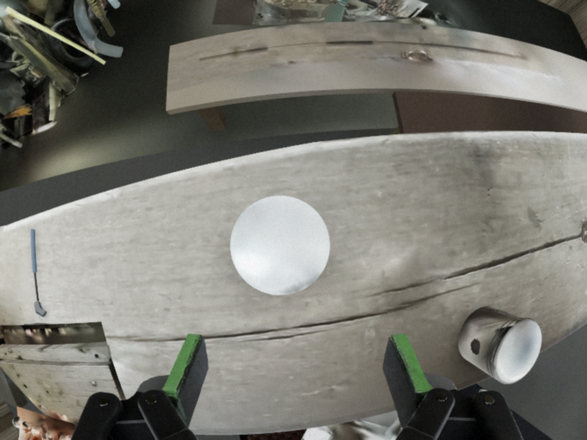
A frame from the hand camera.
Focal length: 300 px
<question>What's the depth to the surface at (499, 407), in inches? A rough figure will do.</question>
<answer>It's 3 inches away.</answer>
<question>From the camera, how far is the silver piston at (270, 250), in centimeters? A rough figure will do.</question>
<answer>20 centimeters from the camera.</answer>
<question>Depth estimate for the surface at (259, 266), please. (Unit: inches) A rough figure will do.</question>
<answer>That's 8 inches.</answer>
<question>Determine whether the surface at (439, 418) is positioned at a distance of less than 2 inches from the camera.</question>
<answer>no</answer>
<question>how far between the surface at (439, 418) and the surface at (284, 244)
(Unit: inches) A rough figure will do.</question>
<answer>Somewhere around 6 inches.</answer>
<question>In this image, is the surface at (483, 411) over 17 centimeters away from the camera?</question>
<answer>no</answer>
